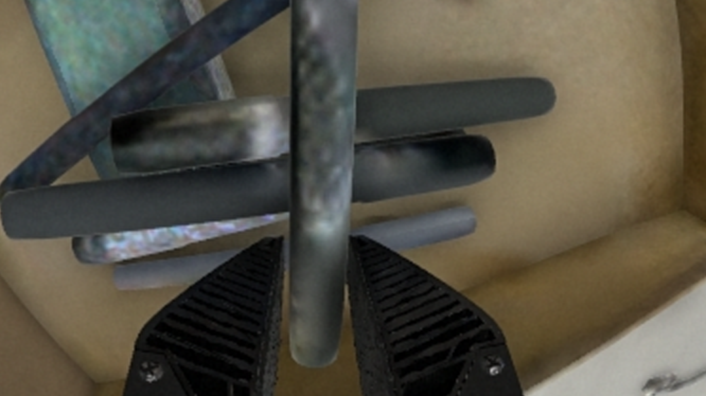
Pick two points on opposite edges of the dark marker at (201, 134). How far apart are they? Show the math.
Physical size ≈ 1.5 cm
Edges: (197, 102), (205, 166)
Size in the image = √((205 − 197)² + (166 − 102)²) = 64 px
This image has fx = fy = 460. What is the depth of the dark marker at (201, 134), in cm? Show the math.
Depth = focal length × physical size / size in the image = 460 × 1.5 / 64 = 10.8 cm
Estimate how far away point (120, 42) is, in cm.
11.5
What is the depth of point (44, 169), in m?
0.114
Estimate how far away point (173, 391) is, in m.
0.072
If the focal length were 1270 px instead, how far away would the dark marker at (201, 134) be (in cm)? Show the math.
Depth = focal length × physical size / size in the image = 1270 × 1.5 / 64 = 29.8 cm
